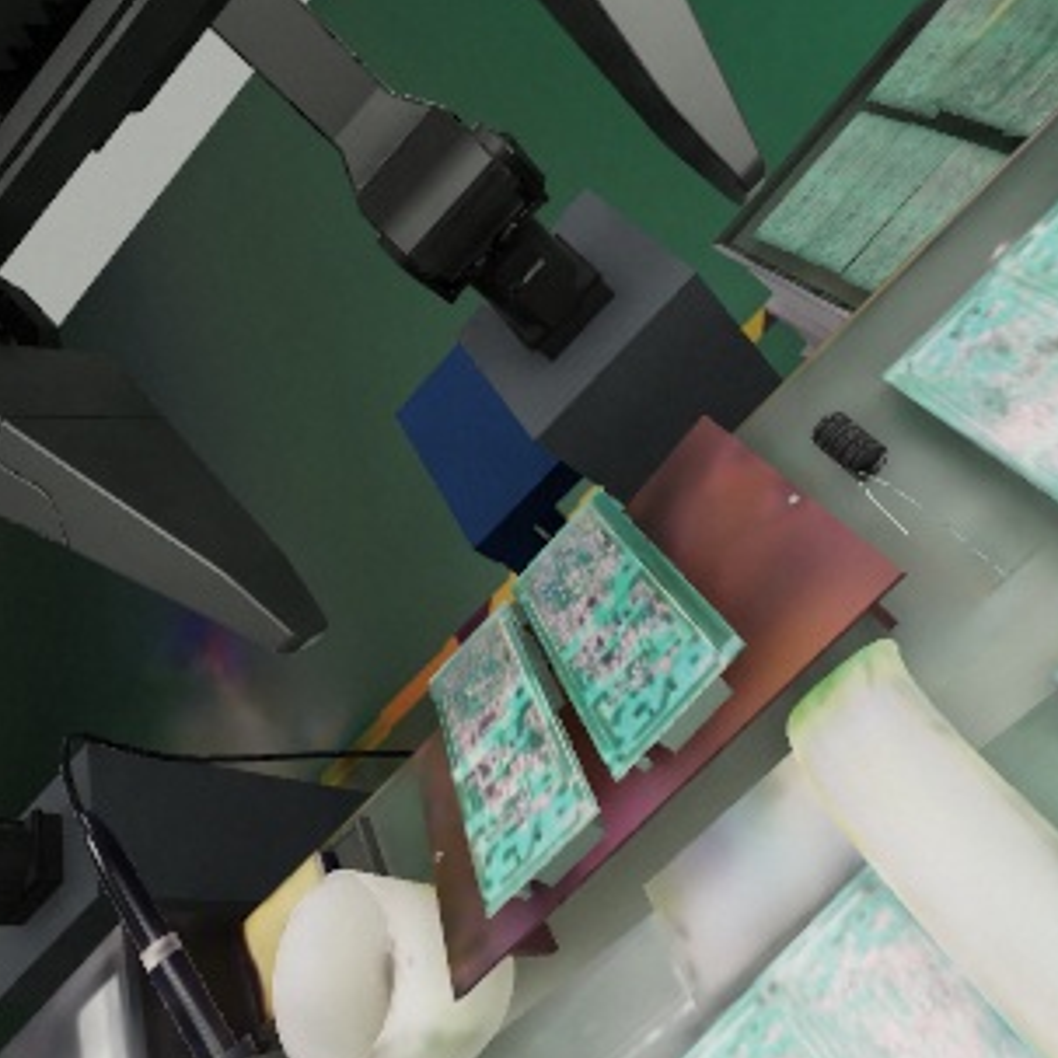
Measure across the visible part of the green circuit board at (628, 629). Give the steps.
Physical span ~ 7.0 cm
Endpoints: (565, 688), (684, 577)
Apparent span = sqrt((684 - 565)**2 + (688 - 577)**2) = 163 px
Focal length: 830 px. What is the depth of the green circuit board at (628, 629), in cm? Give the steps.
Distance from the camera = focal length * physical span / apparent span = 830 * 7.0 / 163 = 35.6 cm
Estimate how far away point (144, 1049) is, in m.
0.39
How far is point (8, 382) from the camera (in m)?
0.12
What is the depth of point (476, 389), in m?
1.02
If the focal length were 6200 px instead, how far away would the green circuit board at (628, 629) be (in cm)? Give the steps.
Distance from the camera = focal length * physical span / apparent span = 6200 * 7.0 / 163 = 266.3 cm
